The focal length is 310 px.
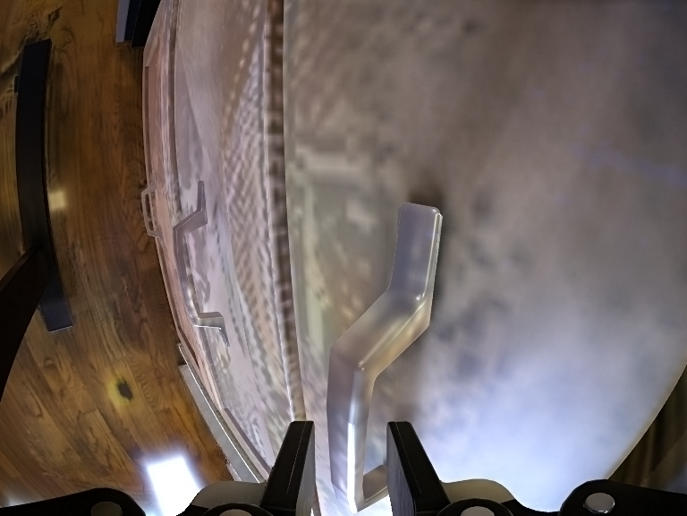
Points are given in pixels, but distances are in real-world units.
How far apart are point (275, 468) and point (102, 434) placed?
3.665ft

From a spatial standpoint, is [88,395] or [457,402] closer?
[457,402]

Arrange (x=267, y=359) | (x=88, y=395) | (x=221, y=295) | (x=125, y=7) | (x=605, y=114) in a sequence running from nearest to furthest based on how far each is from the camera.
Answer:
(x=605, y=114), (x=267, y=359), (x=221, y=295), (x=125, y=7), (x=88, y=395)

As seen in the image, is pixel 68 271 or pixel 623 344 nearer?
pixel 623 344

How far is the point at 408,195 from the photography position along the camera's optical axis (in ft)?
0.234

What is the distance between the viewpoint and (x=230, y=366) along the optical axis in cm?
30.7

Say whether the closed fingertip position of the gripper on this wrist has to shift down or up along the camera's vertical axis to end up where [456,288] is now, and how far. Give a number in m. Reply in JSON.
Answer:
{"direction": "up", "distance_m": 0.046}

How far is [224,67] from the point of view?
14.0 cm

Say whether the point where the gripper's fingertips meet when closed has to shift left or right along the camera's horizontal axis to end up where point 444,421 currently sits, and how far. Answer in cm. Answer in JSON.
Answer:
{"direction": "right", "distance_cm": 2.7}

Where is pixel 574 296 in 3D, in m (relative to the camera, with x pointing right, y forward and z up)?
(0.042, 0.046, -0.007)

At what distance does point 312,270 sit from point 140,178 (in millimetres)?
757

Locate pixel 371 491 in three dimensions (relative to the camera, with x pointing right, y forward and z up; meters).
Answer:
(0.010, 0.090, -0.084)

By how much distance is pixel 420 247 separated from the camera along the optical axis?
0.067m

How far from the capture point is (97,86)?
19.70 inches

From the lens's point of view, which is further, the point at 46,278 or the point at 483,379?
the point at 46,278

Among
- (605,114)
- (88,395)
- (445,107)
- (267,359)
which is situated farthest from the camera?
(88,395)

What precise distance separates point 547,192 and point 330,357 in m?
0.055

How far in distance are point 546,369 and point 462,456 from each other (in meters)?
0.042

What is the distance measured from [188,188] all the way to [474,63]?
0.945 feet

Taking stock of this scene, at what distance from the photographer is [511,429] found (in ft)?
0.198

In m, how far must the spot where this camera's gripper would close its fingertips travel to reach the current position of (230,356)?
0.252

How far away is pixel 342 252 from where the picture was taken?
0.314 feet

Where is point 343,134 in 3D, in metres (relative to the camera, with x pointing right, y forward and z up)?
(0.000, 0.083, 0.035)

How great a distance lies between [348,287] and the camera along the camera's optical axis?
0.320ft

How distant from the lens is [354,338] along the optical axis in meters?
0.066

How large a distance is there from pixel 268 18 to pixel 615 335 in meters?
0.154

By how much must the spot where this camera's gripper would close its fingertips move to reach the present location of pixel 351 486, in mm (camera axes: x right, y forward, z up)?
(1, 3, -15)
